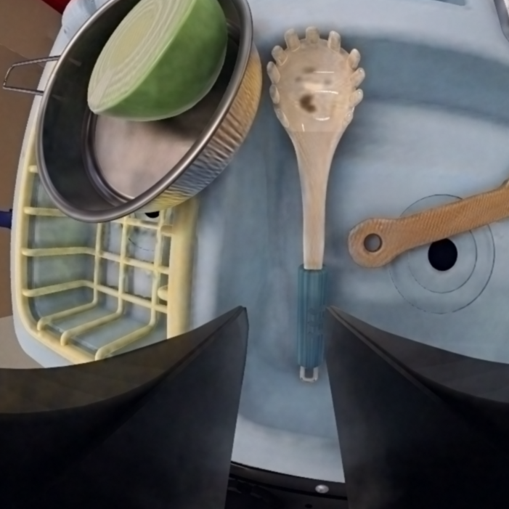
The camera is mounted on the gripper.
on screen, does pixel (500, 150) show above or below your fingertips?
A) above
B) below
A
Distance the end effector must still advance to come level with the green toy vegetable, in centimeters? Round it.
1 cm.
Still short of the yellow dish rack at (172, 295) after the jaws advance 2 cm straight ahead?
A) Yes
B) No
B
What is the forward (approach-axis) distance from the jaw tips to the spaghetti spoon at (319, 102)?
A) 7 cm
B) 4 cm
A
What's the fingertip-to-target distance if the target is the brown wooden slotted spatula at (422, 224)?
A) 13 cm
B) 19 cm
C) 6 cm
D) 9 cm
D
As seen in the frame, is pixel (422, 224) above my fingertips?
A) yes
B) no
A
